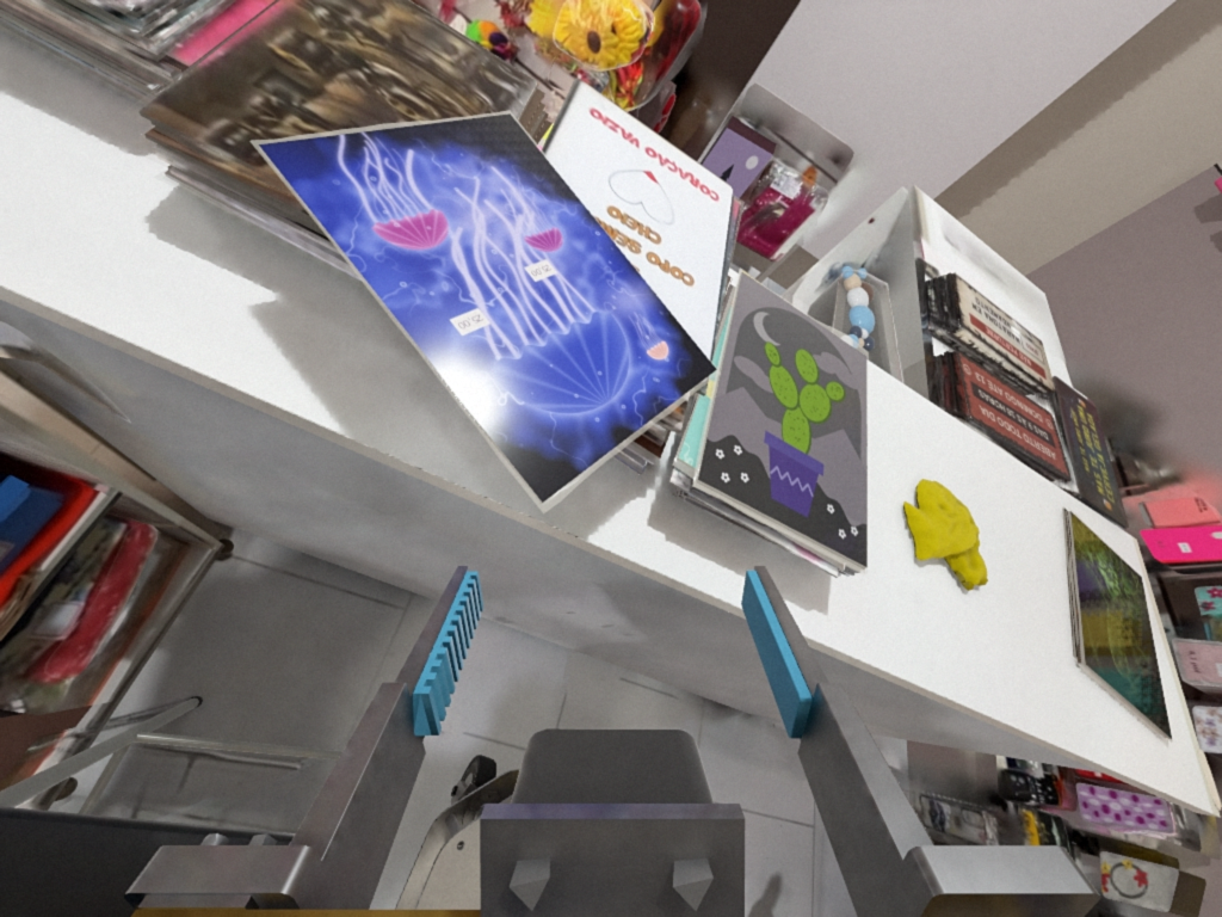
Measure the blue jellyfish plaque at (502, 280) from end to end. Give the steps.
Actual size ≈ 29.7 cm
Opposite edges: (378, 124), (631, 442)
Size in the image = √((631 - 378)² + (442 - 124)²) = 406 px
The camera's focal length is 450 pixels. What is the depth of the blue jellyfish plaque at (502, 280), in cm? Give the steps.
Distance = focal length × actual size / size in the image = 450 × 29.7 / 406 = 32.9 cm
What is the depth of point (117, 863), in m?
0.425
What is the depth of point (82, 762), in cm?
56.2
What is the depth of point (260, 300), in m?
0.361
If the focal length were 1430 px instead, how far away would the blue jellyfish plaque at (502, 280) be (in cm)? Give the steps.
Distance = focal length × actual size / size in the image = 1430 × 29.7 / 406 = 104.6 cm
